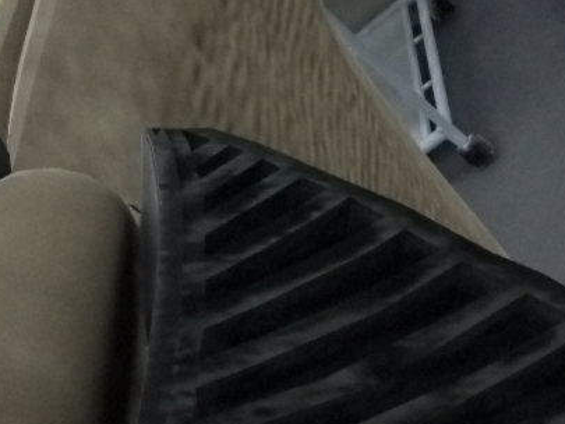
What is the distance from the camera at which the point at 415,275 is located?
56 mm

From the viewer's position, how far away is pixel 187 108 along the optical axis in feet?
0.384

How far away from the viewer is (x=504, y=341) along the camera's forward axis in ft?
0.180

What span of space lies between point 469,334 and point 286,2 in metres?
0.096

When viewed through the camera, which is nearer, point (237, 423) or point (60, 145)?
point (237, 423)

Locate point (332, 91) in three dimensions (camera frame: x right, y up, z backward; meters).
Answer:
(0.006, 0.014, -0.150)

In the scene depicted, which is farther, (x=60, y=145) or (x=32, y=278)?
(x=60, y=145)

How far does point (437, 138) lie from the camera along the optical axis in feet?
6.258

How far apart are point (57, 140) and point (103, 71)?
15 millimetres

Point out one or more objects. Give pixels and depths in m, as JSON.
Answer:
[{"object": "rack", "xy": [408, 91], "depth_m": 1.856}]

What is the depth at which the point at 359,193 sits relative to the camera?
63 millimetres

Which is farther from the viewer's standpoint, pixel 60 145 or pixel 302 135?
pixel 302 135

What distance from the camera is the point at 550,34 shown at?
1.969 metres

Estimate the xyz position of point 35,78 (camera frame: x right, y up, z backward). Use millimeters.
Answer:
(-19, 10, -97)

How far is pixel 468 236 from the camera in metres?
0.180

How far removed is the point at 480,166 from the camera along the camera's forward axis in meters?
1.936
